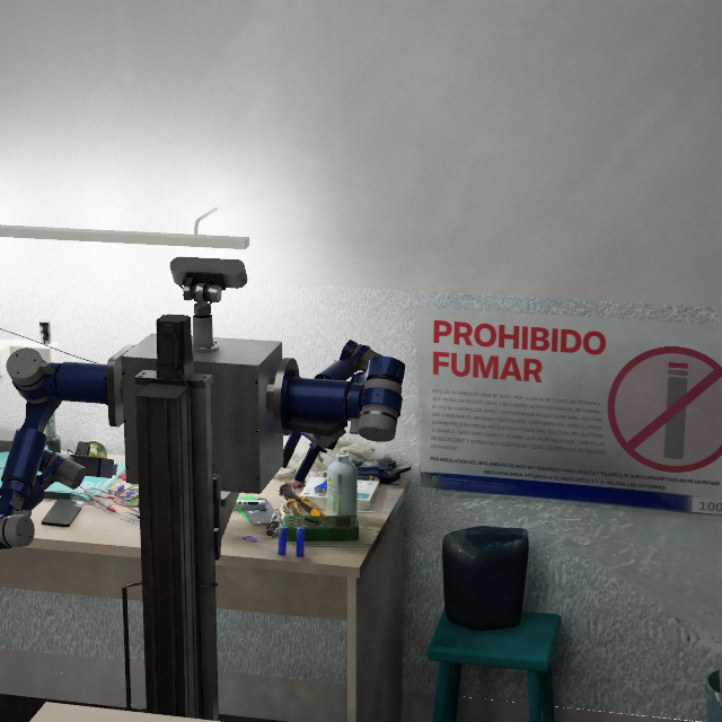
1. distance camera the white bottle located at (x=344, y=502)
In metres, please. Number only.
3.91
2. With the gripper opened to 0.46 m, will the dark rounded container fit between the fingers? Reply YES or NO.
YES
3. What distance separates the white bottle located at (x=344, y=502) from the black phone located at (x=61, y=513)? In metres, please. Number only.
0.67
